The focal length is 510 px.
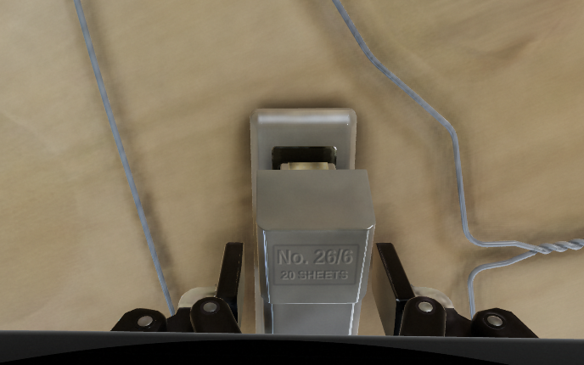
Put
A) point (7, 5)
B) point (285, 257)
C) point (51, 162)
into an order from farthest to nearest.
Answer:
point (51, 162), point (7, 5), point (285, 257)

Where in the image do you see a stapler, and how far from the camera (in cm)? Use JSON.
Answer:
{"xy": [336, 222], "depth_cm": 13.9}

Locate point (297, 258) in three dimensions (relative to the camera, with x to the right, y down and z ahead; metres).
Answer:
(0.001, 0.021, 0.143)

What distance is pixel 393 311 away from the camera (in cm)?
16.8

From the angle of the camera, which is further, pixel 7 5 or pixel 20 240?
pixel 20 240

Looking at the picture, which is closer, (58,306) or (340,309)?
(340,309)

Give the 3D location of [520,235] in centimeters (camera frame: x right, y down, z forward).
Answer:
(9.3, 2.1, 21.2)

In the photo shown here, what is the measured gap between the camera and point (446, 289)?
0.723 ft

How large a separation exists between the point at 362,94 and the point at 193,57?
63mm

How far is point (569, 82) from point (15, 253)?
22.5 centimetres

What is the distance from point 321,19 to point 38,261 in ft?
0.49

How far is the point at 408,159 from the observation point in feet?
0.65

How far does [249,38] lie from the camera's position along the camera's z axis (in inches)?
6.98

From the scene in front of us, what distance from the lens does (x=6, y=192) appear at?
0.642ft

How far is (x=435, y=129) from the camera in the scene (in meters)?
0.19

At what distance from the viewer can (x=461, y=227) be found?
8.25 inches

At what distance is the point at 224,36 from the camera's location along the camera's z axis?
0.579ft

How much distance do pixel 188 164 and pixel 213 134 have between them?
0.052 ft
